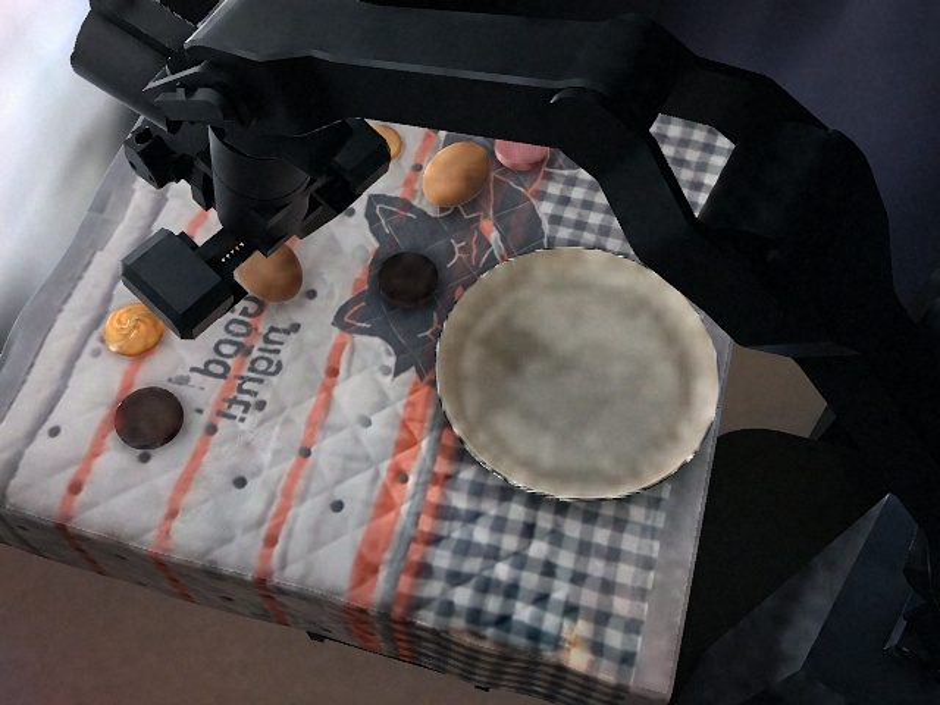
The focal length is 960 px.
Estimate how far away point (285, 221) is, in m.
0.579
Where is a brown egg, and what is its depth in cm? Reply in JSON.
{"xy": [444, 188], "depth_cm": 72.3}
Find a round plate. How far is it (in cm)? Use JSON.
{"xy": [541, 351], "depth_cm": 69.1}
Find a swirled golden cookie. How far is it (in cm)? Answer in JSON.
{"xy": [138, 337], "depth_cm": 68.7}
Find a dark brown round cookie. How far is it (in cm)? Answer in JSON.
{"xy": [397, 275], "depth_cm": 71.3}
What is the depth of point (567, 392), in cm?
67.6
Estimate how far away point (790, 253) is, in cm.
34.9
